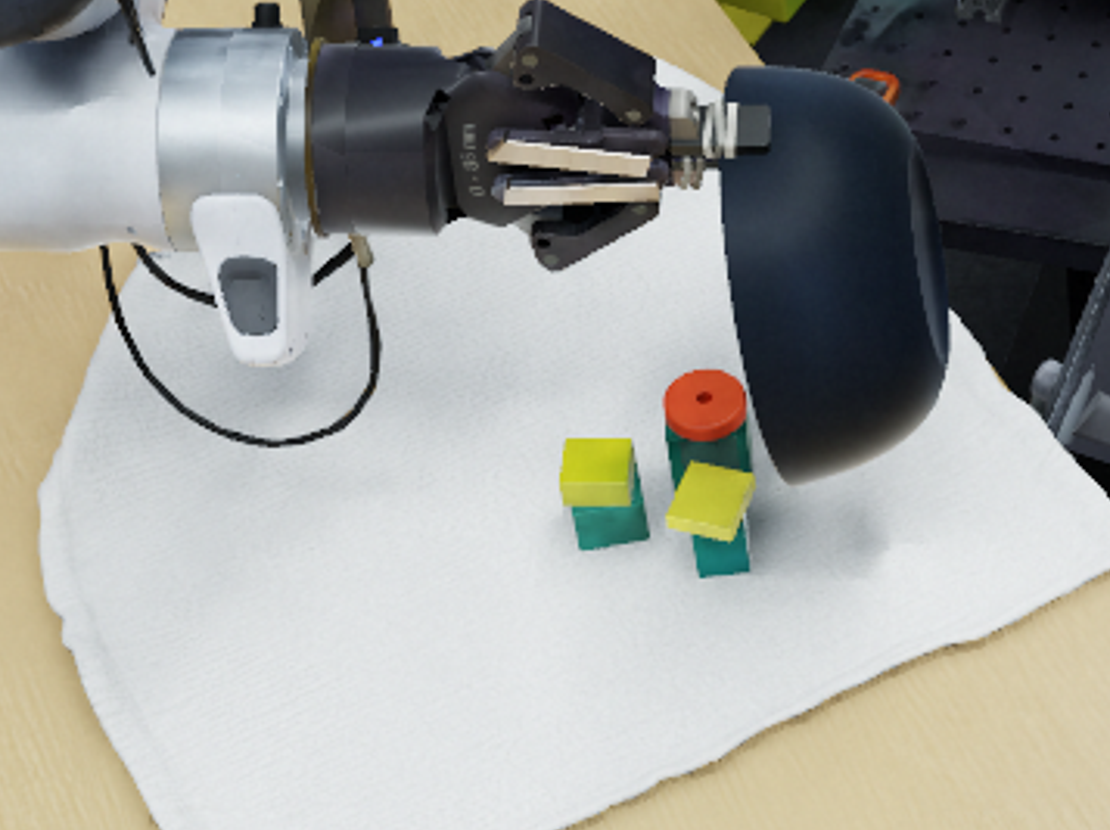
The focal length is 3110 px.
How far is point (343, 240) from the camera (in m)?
1.522
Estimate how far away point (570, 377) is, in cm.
143.3
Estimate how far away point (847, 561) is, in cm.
133.0
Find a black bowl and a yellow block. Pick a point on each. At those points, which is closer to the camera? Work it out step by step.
Black bowl: pixel (831, 327), depth ≈ 117.7 cm
Yellow block: pixel (701, 486), depth ≈ 131.4 cm
Comparison: 117.7 < 131.4
Closer: black bowl
